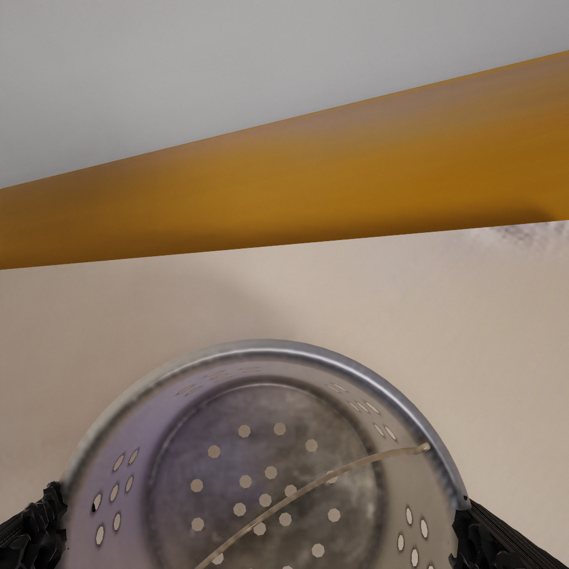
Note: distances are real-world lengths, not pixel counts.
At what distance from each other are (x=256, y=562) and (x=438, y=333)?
0.09 metres

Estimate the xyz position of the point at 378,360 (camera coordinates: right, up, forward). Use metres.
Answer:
(0.031, -0.025, 0.152)

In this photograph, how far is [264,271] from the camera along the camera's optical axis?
0.16 meters

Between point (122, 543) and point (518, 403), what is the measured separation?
0.12 metres

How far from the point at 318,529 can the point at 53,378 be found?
0.10 m

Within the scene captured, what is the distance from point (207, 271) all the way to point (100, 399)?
5.3 cm

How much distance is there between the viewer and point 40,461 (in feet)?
0.47

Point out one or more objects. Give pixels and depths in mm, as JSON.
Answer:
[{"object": "wire handle", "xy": [206, 560], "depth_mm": 95}]

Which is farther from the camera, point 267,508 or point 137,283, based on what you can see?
point 137,283

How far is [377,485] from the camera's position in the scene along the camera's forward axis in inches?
4.48

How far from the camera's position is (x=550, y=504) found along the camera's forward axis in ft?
0.48

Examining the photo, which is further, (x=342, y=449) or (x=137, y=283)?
(x=137, y=283)

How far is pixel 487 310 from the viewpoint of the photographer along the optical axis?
6.11 inches

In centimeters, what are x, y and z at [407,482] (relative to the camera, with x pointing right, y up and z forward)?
(2.6, -4.2, 9.8)

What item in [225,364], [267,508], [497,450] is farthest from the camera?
[497,450]

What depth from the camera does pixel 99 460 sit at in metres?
0.08

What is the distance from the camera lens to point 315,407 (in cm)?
11.6

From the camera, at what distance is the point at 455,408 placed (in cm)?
14.9
